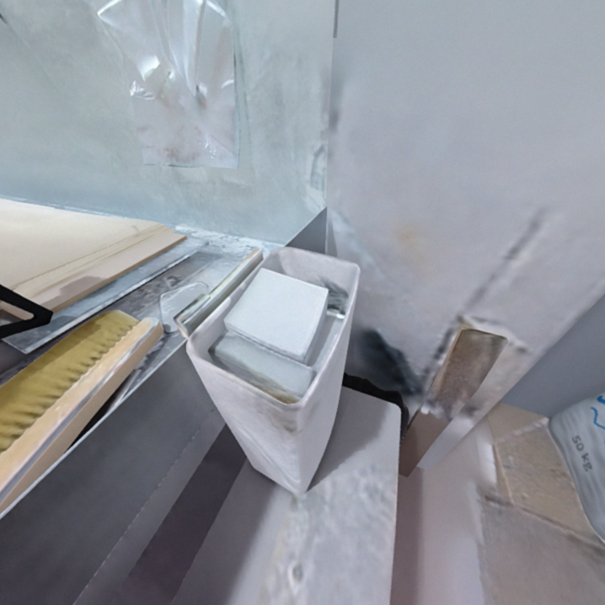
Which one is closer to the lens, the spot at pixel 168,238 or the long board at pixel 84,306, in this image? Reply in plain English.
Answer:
The closer one is the long board at pixel 84,306.
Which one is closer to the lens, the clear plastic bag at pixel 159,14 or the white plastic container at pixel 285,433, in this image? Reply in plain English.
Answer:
The closer one is the white plastic container.
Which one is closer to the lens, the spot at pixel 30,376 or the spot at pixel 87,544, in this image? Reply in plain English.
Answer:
The closer one is the spot at pixel 87,544.
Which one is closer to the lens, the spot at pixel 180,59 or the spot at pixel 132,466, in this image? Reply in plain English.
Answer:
The closer one is the spot at pixel 132,466.
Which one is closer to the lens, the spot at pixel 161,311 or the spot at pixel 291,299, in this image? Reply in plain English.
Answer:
The closer one is the spot at pixel 291,299.
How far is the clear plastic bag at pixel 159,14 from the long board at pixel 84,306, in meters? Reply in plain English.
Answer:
approx 0.419 m
